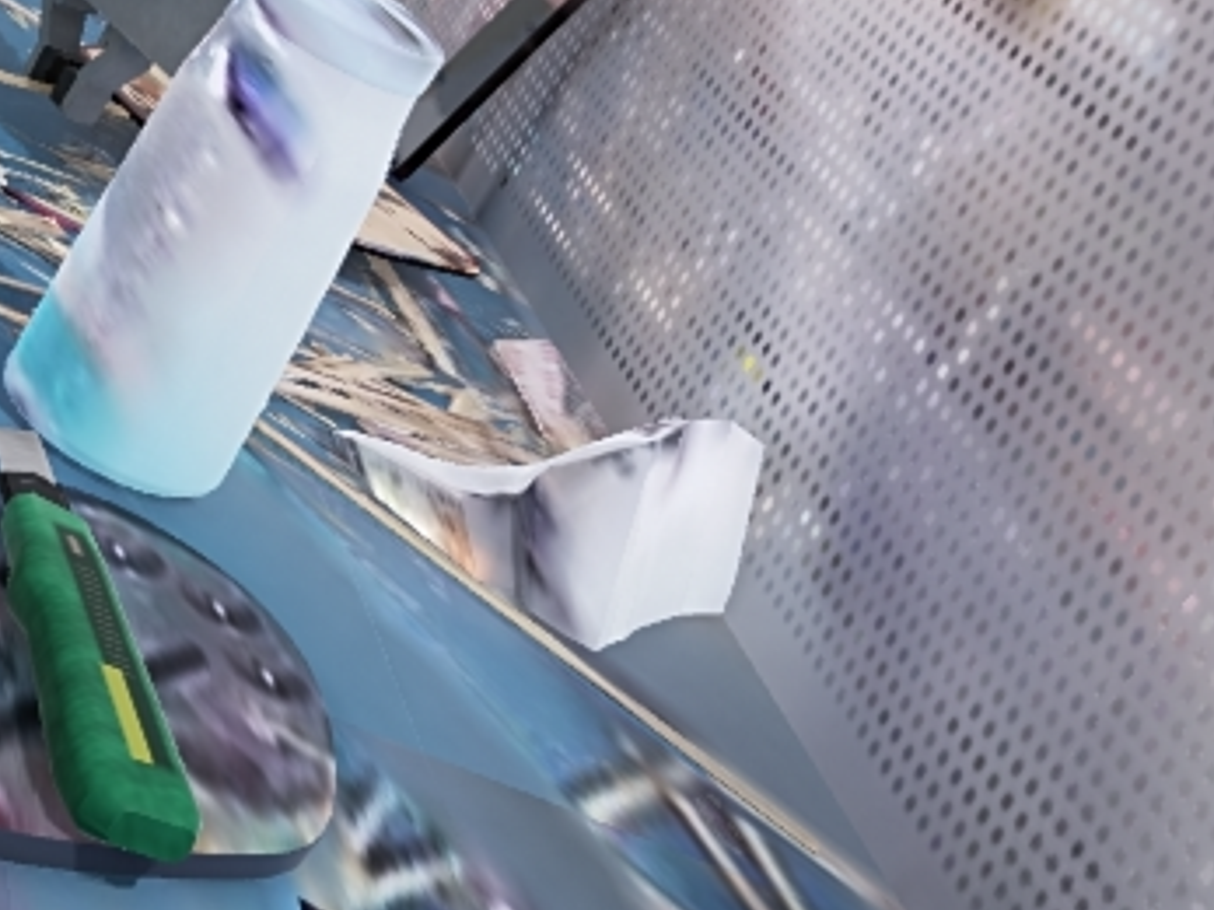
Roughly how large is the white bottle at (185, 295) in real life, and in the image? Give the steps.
Actual size: about 14.7 cm
Edge pixels: (87, 466), (321, 60)
Size in pixels = sqrt((321 - 87)^2 + (466 - 60)^2) = 469 px
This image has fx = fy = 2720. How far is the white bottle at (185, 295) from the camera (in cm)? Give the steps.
Distance from the camera = focal length * actual size / size in pixels = 2720 * 14.7 / 469 = 85.3 cm
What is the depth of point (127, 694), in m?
0.669
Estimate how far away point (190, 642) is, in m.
0.761
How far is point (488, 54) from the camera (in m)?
1.409
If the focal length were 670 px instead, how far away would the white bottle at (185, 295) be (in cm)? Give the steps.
Distance from the camera = focal length * actual size / size in pixels = 670 * 14.7 / 469 = 21.0 cm
